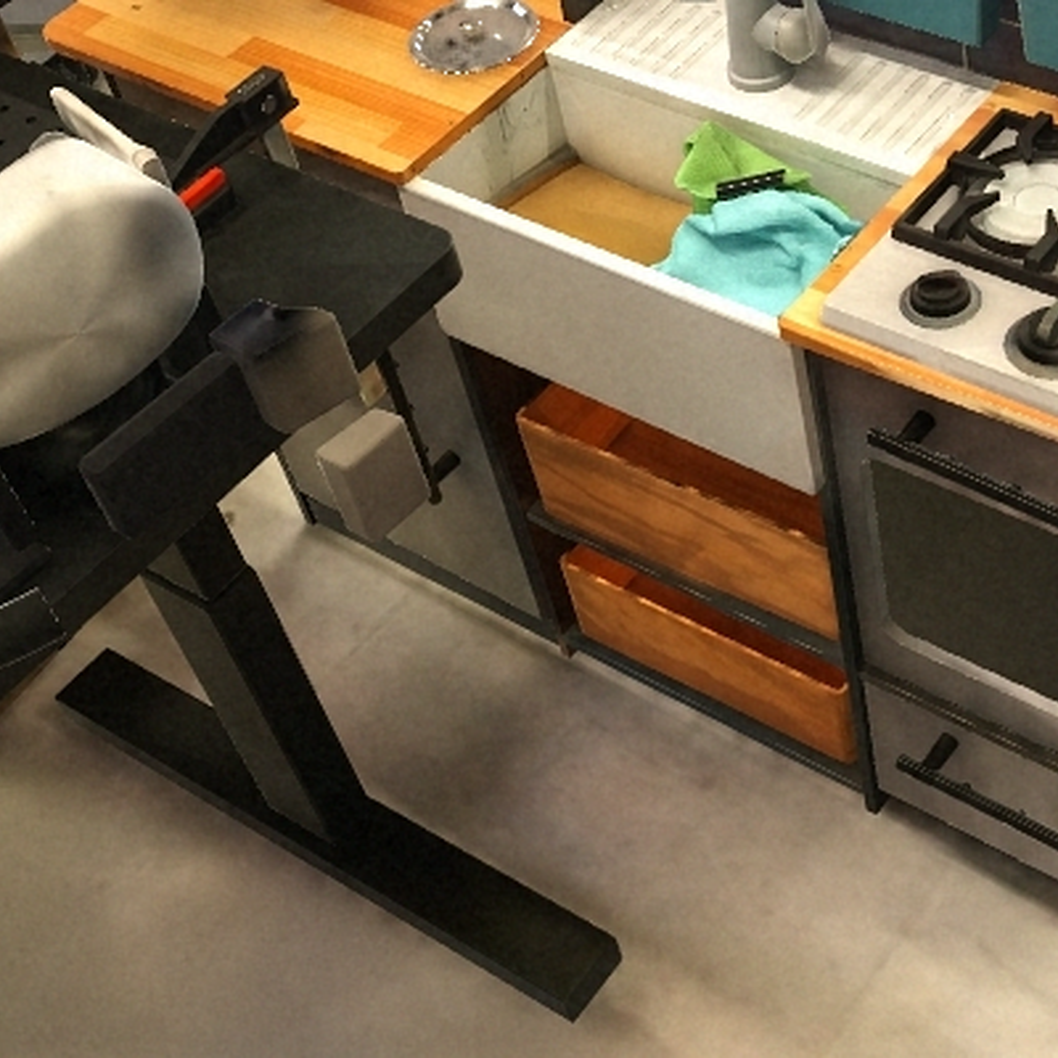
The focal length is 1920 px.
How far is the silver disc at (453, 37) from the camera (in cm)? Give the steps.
Actual size ~ 9.6 cm
Opposite edges: (410, 37), (533, 37)
Size in the image = 533 - 410 = 123 px
Depth = focal length * actual size / size in the image = 1920 * 9.6 / 123 = 149.9 cm
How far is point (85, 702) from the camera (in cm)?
175.2
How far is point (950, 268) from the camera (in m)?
1.194
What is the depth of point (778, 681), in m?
1.583
